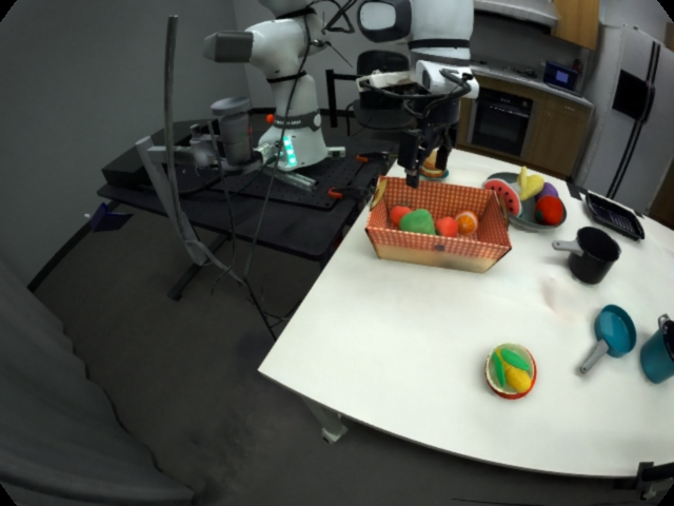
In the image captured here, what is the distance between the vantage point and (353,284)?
518mm

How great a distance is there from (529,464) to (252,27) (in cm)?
91.7

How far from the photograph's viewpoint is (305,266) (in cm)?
159.3

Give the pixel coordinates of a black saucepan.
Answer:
(593,252)

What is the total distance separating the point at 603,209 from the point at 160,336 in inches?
81.80

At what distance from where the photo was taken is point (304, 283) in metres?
1.51

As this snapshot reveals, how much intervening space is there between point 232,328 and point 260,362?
256 mm

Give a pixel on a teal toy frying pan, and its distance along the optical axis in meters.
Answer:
(618,322), 0.368 meters

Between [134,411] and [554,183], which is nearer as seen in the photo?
[554,183]

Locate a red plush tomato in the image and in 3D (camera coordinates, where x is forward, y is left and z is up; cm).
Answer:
[543, 212], at (54.4, -49.7, 9.7)

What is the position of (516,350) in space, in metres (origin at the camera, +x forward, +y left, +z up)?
(0.358, -0.280, -0.152)

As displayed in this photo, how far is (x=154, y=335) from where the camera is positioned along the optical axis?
4.283 ft

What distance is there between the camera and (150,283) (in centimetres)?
158.7

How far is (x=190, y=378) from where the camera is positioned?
3.719ft

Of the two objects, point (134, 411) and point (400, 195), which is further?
point (134, 411)

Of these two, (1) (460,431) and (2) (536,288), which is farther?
(2) (536,288)

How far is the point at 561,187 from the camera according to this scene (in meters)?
0.72

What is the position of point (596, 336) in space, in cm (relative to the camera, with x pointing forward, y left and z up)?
(36.3, -50.4, -16.2)

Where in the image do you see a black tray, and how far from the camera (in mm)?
[622, 220], 584 mm

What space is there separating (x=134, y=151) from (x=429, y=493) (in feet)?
6.09

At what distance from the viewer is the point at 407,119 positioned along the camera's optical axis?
6.415 ft
